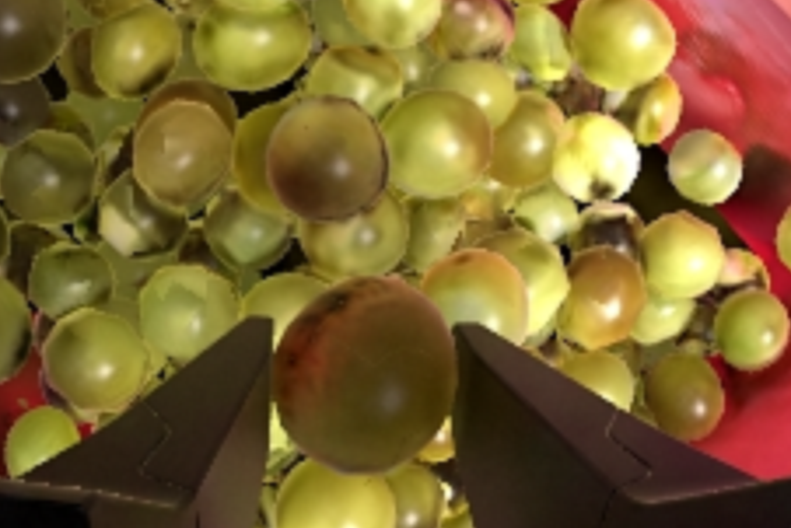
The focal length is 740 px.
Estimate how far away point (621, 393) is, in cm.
21.8
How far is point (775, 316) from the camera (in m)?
0.214
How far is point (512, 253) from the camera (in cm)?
20.0
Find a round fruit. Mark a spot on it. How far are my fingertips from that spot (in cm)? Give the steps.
Where the fingertips would meet: pixel (354, 352), depth ~ 11.0 cm
Round fruit: pixel (365, 372), depth ~ 9.0 cm
Ahead = object depth - fingertip depth = 9.0 - 11.0 = -2.0 cm
Right of the fingertips ~ 0.0 cm
Down from the fingertips ~ -0.2 cm
Distance = sqrt(ahead**2 + right**2 + down**2) = sqrt((-2.0)**2 + 0.0**2 + (-0.2)**2) = 2.0 cm
